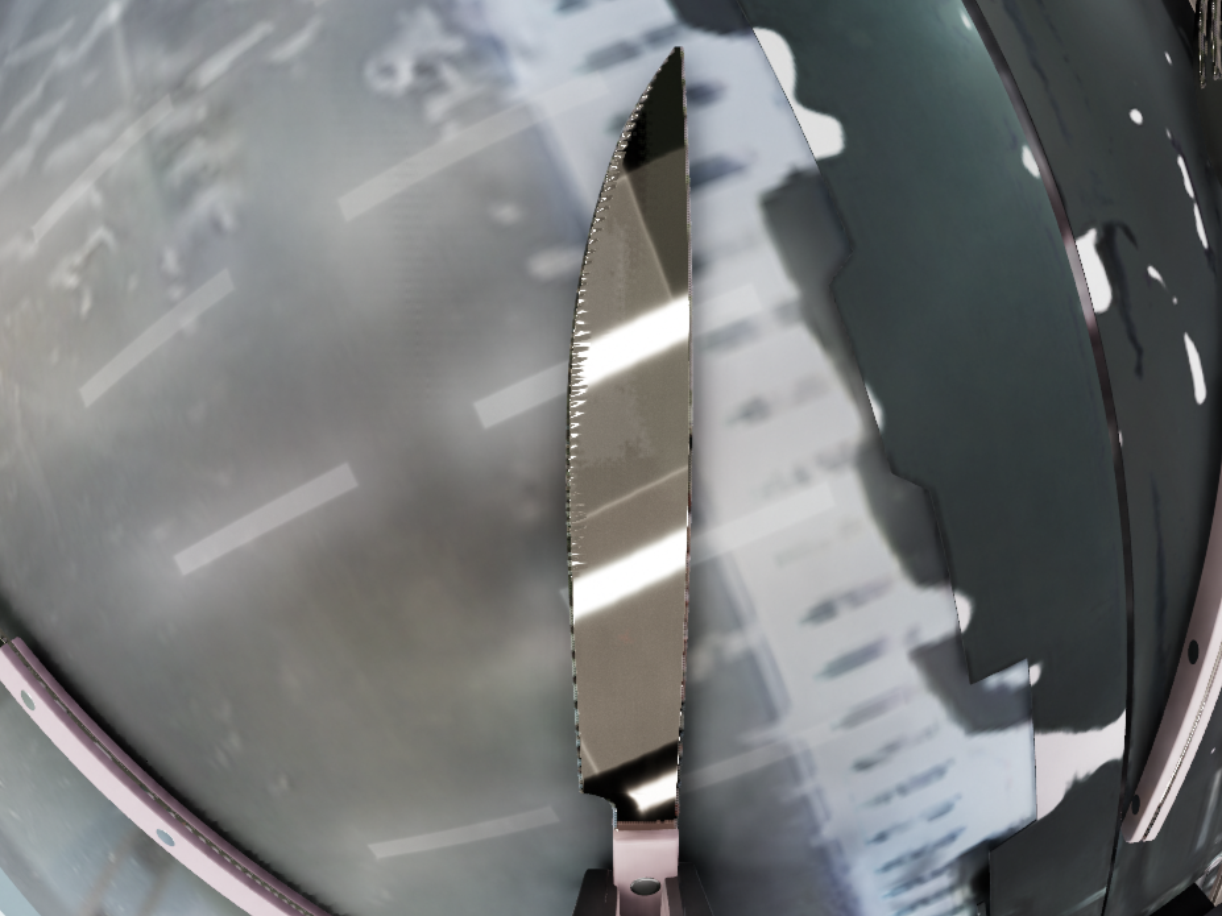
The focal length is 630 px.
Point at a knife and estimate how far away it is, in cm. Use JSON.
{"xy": [645, 332], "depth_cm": 7.9}
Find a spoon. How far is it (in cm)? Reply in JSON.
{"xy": [185, 842], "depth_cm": 9.8}
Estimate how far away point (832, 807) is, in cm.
10.1
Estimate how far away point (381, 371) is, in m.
0.09
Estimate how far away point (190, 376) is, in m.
0.09
